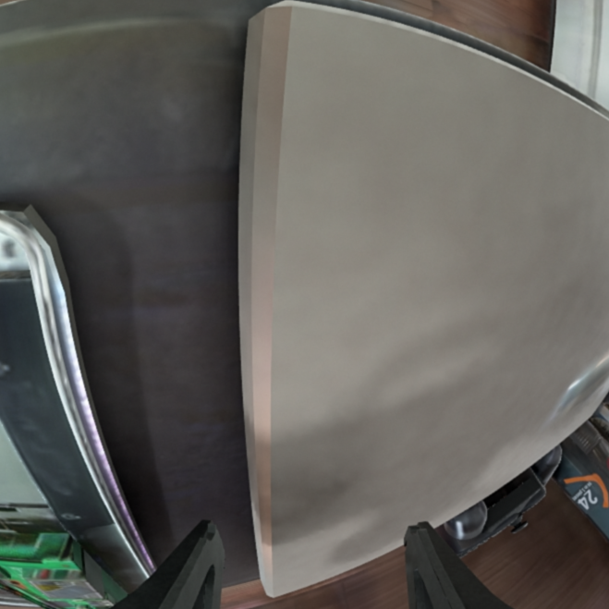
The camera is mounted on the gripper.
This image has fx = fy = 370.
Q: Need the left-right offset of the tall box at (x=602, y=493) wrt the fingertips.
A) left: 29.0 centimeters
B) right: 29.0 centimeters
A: B
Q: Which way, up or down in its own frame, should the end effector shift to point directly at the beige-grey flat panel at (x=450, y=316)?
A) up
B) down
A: A
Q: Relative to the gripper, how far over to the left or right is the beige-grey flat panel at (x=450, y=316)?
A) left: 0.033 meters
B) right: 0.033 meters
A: B
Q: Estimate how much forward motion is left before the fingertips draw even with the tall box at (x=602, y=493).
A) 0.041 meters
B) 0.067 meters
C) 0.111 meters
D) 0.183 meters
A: C
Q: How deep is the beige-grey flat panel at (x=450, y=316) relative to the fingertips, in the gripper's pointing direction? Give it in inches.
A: 0.7 inches.
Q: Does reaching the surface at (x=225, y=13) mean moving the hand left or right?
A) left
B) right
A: A
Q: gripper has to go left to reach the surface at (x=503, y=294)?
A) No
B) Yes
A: A
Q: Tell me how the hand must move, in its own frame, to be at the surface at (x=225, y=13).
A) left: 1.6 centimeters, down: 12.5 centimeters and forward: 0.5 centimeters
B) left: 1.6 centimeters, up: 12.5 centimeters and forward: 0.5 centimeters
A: B
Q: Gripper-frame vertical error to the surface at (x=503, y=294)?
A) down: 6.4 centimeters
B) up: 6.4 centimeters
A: B
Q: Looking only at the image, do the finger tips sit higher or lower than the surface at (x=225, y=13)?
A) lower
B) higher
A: A
